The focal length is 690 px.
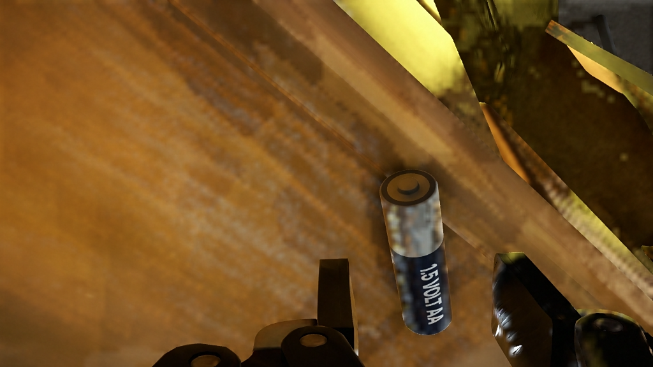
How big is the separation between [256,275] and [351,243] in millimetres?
29

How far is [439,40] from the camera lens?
12.45 inches

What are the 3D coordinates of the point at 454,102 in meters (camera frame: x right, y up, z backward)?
(0.049, 0.031, -0.264)

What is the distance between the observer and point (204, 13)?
14.4 centimetres

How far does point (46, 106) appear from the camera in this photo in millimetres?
156

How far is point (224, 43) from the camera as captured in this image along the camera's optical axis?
0.149m

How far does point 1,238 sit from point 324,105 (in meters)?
0.092

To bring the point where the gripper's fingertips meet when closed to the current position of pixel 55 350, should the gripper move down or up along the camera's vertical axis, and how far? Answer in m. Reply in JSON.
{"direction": "down", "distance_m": 0.024}

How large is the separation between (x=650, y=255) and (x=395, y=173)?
0.728 feet

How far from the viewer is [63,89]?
153mm

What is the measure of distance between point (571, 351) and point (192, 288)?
108 mm

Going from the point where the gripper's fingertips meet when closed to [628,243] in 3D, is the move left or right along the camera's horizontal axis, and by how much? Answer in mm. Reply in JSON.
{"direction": "right", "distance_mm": 249}

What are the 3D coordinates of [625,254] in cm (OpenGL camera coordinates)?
(16.6, -4.0, -38.6)

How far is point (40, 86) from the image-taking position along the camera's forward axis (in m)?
0.152

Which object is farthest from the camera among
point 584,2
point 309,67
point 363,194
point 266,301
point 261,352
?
point 584,2

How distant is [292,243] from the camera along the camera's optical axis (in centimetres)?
18.7

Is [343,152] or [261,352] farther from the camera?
[343,152]

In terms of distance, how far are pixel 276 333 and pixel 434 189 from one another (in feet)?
0.180

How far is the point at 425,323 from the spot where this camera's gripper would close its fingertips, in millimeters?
25

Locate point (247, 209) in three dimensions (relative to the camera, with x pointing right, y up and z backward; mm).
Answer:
(-20, -7, -178)

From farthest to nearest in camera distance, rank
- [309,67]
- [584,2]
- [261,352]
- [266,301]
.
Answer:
[584,2], [266,301], [309,67], [261,352]

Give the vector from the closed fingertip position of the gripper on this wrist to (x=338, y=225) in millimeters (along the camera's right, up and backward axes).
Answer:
(-18, 16, -16)

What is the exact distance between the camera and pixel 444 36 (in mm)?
332

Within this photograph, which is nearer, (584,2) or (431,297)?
(431,297)

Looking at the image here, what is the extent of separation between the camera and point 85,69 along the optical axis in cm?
15.0

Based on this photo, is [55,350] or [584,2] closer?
[55,350]
